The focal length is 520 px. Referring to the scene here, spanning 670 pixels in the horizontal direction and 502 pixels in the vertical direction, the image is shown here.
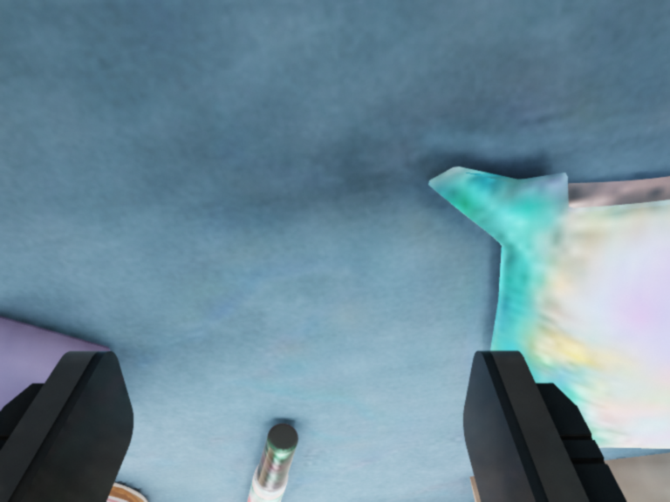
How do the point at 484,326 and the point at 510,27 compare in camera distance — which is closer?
the point at 510,27

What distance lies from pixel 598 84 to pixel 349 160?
0.188 ft

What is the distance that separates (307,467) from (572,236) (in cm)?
18.7

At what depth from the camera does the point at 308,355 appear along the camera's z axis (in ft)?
0.614

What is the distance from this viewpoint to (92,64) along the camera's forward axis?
0.107 metres

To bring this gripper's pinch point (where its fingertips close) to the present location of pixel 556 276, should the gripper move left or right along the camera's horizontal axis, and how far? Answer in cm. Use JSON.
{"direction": "right", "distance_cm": 6.5}

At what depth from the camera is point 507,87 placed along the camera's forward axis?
0.371ft

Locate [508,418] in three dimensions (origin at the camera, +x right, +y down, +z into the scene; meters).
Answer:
(0.025, 0.024, 0.075)

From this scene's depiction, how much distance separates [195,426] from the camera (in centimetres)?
22.5

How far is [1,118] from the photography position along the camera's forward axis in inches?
4.54

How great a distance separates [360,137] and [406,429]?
0.510ft

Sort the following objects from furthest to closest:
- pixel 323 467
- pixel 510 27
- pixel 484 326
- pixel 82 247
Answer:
pixel 323 467 > pixel 484 326 > pixel 82 247 > pixel 510 27

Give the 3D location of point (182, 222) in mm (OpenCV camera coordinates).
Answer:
(-41, -8, 139)

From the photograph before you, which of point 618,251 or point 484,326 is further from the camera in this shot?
point 484,326

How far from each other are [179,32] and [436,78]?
0.053 meters

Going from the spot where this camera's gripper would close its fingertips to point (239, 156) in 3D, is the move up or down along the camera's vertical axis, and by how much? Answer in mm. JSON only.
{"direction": "up", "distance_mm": 48}

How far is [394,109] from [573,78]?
0.039 m

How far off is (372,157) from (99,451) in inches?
3.29

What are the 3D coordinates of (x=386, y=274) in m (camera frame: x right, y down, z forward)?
(0.015, 0.007, 0.156)

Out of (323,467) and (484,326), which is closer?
(484,326)

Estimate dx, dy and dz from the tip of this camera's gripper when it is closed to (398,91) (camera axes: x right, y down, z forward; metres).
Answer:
(0.021, -0.060, 0.020)

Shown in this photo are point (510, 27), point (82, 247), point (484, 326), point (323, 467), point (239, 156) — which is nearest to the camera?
point (510, 27)

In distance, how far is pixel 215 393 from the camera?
8.07 inches

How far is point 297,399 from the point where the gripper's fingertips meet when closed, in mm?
122

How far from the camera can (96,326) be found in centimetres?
17.1

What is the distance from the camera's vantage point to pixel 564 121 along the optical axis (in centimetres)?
12.0

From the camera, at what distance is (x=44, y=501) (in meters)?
0.069
